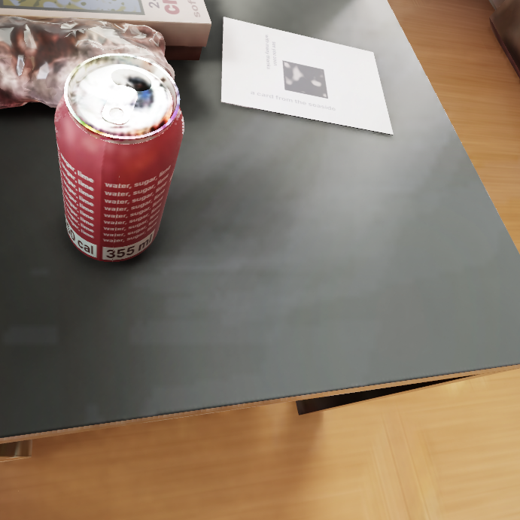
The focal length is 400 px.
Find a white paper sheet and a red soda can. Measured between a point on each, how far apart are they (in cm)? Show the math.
White paper sheet: pixel (256, 71), depth ≈ 40.9 cm
Red soda can: pixel (104, 147), depth ≈ 18.3 cm
Offset across the image ≈ 16.3 cm
Depth offset = 40.9 - 18.3 = 22.6 cm
Distance = √(offset across the image² + depth offset²) = √(16.3² + 22.6²) = 27.9 cm
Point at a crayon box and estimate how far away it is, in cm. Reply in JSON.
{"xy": [165, 7], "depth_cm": 35.3}
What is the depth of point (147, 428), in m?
0.659
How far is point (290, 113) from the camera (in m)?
0.393
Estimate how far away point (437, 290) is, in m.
0.338
